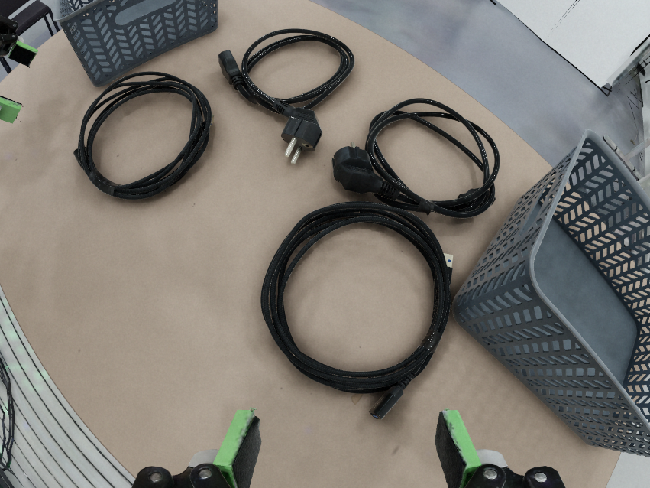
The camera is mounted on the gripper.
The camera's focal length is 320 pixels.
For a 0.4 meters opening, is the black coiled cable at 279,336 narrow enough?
yes
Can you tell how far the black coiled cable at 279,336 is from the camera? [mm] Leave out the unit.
238
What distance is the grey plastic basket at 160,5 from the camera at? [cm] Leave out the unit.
32.0
